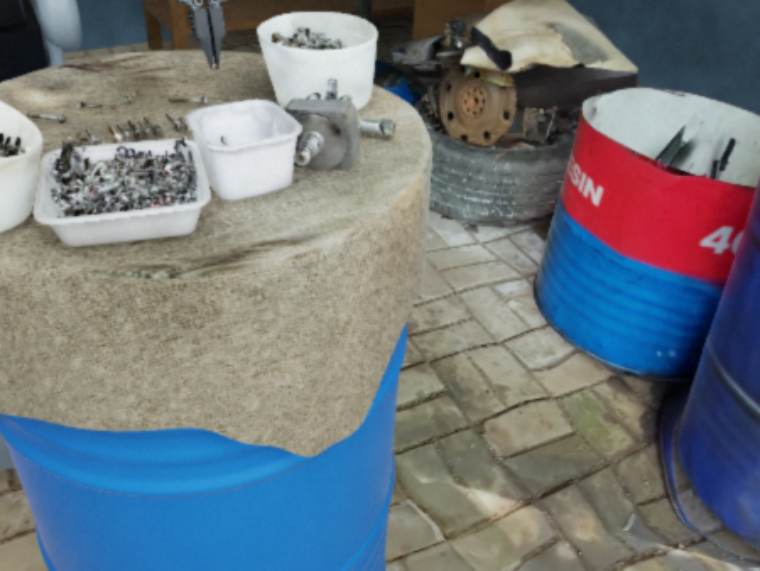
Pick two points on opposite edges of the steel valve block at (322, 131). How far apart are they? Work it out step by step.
Actual size ≈ 7.7 cm
Opposite edges: (322, 100), (322, 170)
Size in the image = 170 - 100 = 70 px
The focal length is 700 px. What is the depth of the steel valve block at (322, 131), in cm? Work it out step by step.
Distance = focal length * actual size / size in the image = 700 * 7.7 / 70 = 77.0 cm
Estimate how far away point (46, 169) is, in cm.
66.2
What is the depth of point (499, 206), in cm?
228.2
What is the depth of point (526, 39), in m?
2.008
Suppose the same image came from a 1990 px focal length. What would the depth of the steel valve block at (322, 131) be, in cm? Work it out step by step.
Distance = focal length * actual size / size in the image = 1990 * 7.7 / 70 = 218.9 cm
